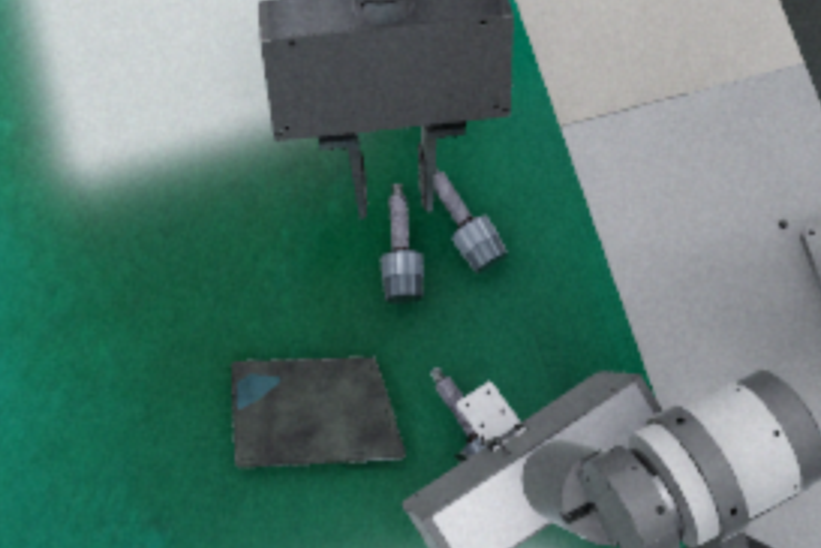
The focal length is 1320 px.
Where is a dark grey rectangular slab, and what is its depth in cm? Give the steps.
Position in the image: (320, 420)
Endpoints: (232, 415), (390, 407)
Apparent span = sqrt((390 - 232)^2 + (415 - 407)^2) = 158 px
Real span ≈ 11.8 cm
Depth = focal length * real span / apparent span = 1320 * 11.8 / 158 = 98.6 cm
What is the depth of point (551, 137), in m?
1.052
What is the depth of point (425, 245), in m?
1.029
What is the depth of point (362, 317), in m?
1.014
